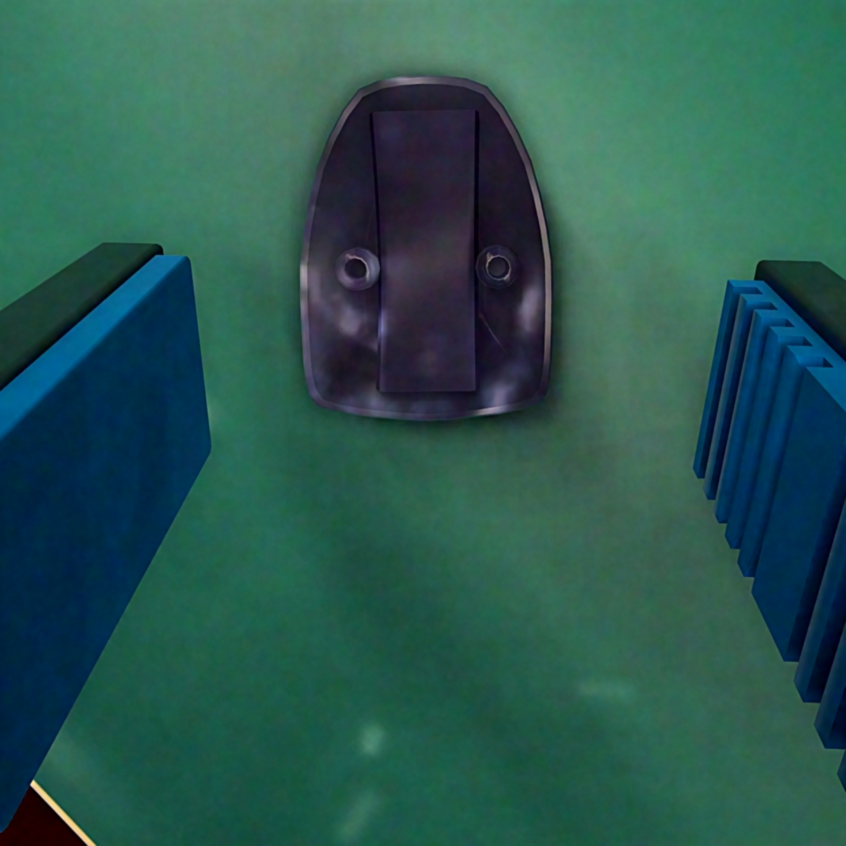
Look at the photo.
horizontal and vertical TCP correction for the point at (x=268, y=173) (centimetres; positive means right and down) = (-2.8, -0.9)
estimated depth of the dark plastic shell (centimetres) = 12.3
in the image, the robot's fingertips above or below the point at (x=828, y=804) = above
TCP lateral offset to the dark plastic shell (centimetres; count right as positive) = -0.1
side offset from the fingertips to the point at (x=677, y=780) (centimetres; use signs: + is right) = 3.9
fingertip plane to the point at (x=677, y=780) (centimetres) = 2.5
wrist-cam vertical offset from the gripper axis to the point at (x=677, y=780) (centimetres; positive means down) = 8.8
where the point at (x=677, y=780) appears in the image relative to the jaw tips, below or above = below
